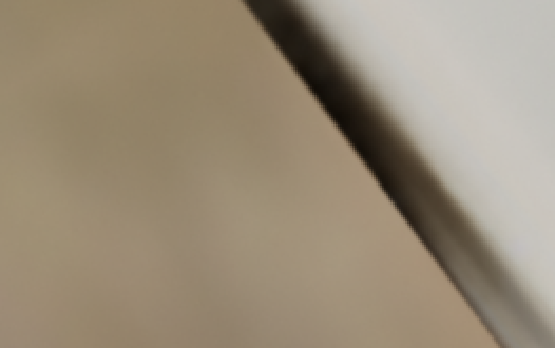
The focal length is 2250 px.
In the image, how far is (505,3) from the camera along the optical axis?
87.4 cm

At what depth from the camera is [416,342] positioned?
127.1cm

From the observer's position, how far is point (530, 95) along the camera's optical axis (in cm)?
94.2

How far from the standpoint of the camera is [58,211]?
131.7 centimetres

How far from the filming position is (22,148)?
4.367 ft

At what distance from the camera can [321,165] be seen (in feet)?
4.290

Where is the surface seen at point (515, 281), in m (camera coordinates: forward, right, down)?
(1.308, 0.137, 0.062)

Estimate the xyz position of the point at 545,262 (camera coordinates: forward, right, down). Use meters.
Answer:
(1.174, 0.138, 0.046)

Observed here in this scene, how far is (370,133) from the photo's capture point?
4.805 feet

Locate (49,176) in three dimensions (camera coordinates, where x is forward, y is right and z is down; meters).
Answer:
(1.324, -0.134, 0.001)

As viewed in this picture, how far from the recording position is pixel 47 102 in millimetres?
1338

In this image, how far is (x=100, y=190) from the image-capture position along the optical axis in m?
1.318
